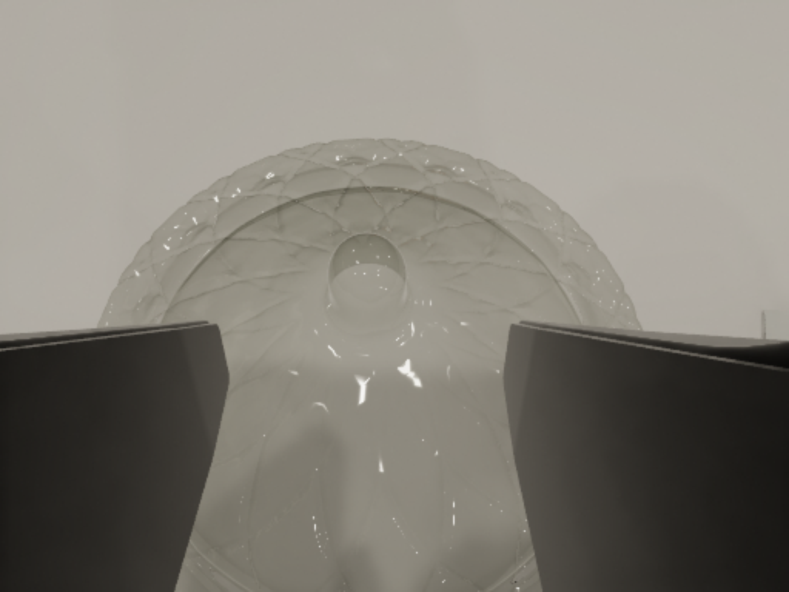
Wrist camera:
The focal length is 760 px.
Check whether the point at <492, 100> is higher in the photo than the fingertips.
yes

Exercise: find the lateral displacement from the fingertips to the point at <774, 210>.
right 104 mm

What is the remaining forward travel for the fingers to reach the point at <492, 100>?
121 mm

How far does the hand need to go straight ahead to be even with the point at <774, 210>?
89 mm

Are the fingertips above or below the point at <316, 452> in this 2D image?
above

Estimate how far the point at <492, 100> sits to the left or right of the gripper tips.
right 32 mm

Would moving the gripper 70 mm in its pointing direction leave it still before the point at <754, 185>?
yes

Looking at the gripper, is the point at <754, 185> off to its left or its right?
right

